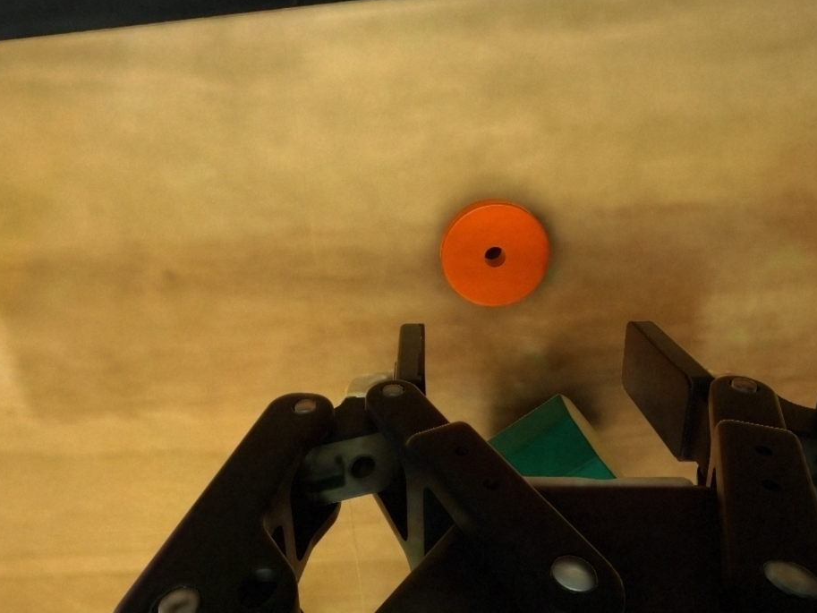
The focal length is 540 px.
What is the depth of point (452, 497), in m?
0.08
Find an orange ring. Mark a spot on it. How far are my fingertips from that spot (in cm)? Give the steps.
Where the fingertips would meet: pixel (520, 344), depth ≈ 16.7 cm
Orange ring: pixel (477, 234), depth ≈ 18.5 cm
Forward = object depth - fingertip depth = 18.5 - 16.7 = 1.8 cm
Right of the fingertips ≈ -1.0 cm
Down from the fingertips ≈ -3.5 cm
Straight-line distance = sqrt(forward^2 + right^2 + down^2) = sqrt(1.8^2 + (-1.0)^2 + (-3.5)^2) = 4.1 cm
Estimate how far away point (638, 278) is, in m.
0.20
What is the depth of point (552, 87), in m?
0.18
